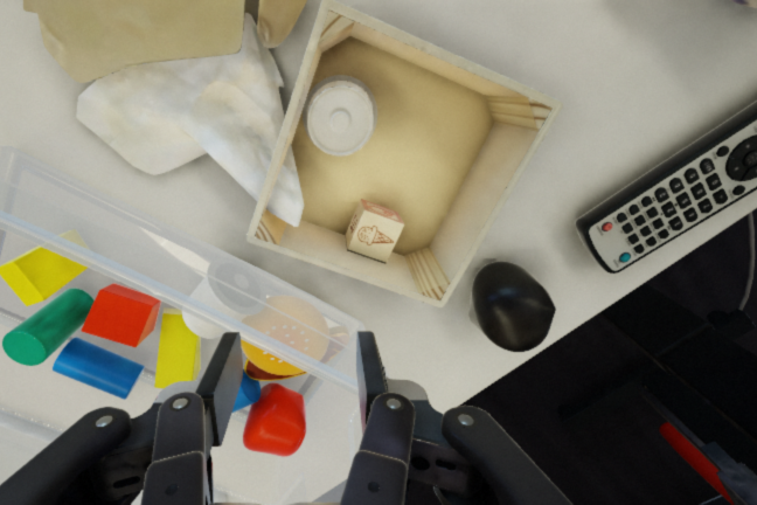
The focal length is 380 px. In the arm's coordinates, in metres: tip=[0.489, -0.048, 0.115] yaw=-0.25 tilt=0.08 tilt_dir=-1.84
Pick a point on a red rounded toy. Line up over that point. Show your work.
Red rounded toy: pixel (283, 416)
Where the gripper would land: (313, 229)
Error right in the picture ≈ -0.024 m
Error up in the picture ≈ -0.143 m
Picture right, in the arm's axes = (cos(yaw), sin(yaw)) = (cos(-0.25), sin(-0.25)) = (0.969, -0.247)
Picture up, in the arm's axes = (-sin(yaw), cos(yaw)) = (0.247, 0.969)
Move = error right × picture right + error up × picture up = -0.024 × (0.969, -0.247) + (-0.143) × (0.247, 0.969) = (-0.059, -0.133) m
Target = tip + move = (0.489, -0.048) + (-0.059, -0.133) = (0.430, -0.181) m
Distance to move = √((-0.059)² + (-0.133)²) = 0.145 m
Lined up before moving (within 0.02 m)? 0.145 ≥ 0.02, so no
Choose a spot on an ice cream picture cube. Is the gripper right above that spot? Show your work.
Ice cream picture cube: pixel (368, 227)
Where the gripper would land: (313, 229)
Error right in the picture ≈ 0.038 m
Error up in the picture ≈ 0.014 m
Picture right, in the arm's axes = (cos(yaw), sin(yaw)) = (cos(-0.25), sin(-0.25)) = (0.969, -0.247)
Picture up, in the arm's axes = (-sin(yaw), cos(yaw)) = (0.247, 0.969)
Move = error right × picture right + error up × picture up = 0.038 × (0.969, -0.247) + 0.014 × (0.247, 0.969) = (0.040, 0.004) m
Target = tip + move = (0.489, -0.048) + (0.040, 0.004) = (0.529, -0.044) m
Distance to move = √(0.040² + 0.004²) = 0.040 m
Lined up (within 0.02 m)? 0.040 ≥ 0.02, so no
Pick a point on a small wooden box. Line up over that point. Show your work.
Small wooden box: pixel (431, 154)
Where the gripper would land: (313, 229)
Error right in the picture ≈ 0.083 m
Error up in the picture ≈ 0.056 m
Picture right, in the arm's axes = (cos(yaw), sin(yaw)) = (cos(-0.25), sin(-0.25)) = (0.969, -0.247)
Picture up, in the arm's axes = (-sin(yaw), cos(yaw)) = (0.247, 0.969)
Move = error right × picture right + error up × picture up = 0.083 × (0.969, -0.247) + 0.056 × (0.247, 0.969) = (0.094, 0.034) m
Target = tip + move = (0.489, -0.048) + (0.094, 0.034) = (0.583, -0.014) m
Distance to move = √(0.094² + 0.034²) = 0.100 m
Lined up before moving (within 0.02 m)? 0.100 ≥ 0.02, so no
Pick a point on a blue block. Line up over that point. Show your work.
Blue block: pixel (119, 380)
Where the gripper would land: (313, 229)
Error right in the picture ≈ -0.157 m
Error up in the picture ≈ -0.120 m
Picture right, in the arm's axes = (cos(yaw), sin(yaw)) = (cos(-0.25), sin(-0.25)) = (0.969, -0.247)
Picture up, in the arm's axes = (-sin(yaw), cos(yaw)) = (0.247, 0.969)
Move = error right × picture right + error up × picture up = -0.157 × (0.969, -0.247) + (-0.120) × (0.247, 0.969) = (-0.182, -0.078) m
Target = tip + move = (0.489, -0.048) + (-0.182, -0.078) = (0.307, -0.126) m
Distance to move = √((-0.182)² + (-0.078)²) = 0.198 m
Lined up before moving (within 0.02 m)? 0.198 ≥ 0.02, so no
